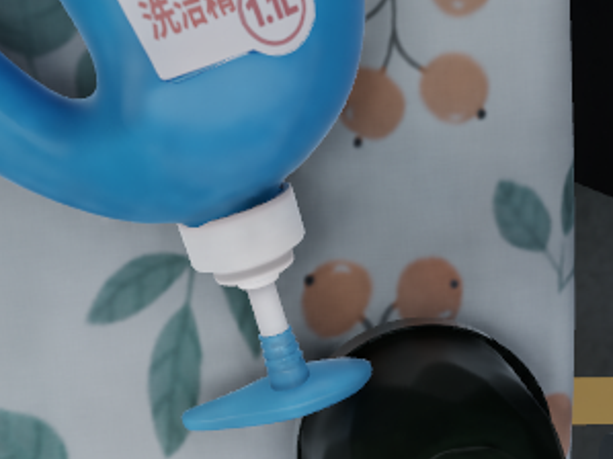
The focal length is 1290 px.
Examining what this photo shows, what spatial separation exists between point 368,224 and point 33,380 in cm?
11.8

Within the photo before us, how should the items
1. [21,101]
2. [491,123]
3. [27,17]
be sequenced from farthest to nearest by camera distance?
1. [491,123]
2. [27,17]
3. [21,101]

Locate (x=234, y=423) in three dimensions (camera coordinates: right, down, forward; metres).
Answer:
(-0.022, 0.058, 0.387)

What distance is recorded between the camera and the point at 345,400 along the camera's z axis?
15.40 inches

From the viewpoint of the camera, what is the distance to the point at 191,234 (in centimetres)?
36.7

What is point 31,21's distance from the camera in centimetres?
38.9

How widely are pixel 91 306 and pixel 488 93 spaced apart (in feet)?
0.467

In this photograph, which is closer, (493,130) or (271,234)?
(271,234)

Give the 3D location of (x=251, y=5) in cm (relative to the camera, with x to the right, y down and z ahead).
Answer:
(-1.4, -5.8, 33.3)

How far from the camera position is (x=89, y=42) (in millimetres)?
338

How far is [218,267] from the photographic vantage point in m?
0.366

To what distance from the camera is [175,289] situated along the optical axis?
411 millimetres

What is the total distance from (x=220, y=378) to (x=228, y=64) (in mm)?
125

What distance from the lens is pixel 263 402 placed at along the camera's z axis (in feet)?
1.263

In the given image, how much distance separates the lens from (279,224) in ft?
1.201

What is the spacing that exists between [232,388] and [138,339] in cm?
3.5

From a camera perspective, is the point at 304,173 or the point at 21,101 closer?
the point at 21,101
